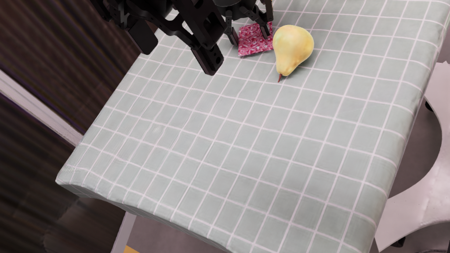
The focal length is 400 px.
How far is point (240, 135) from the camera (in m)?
0.708
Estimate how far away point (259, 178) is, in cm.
64.6
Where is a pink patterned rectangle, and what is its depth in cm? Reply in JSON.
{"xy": [250, 38], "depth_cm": 82.6}
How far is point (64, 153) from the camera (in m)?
1.038
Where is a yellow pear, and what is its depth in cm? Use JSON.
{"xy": [287, 45], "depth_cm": 70.3}
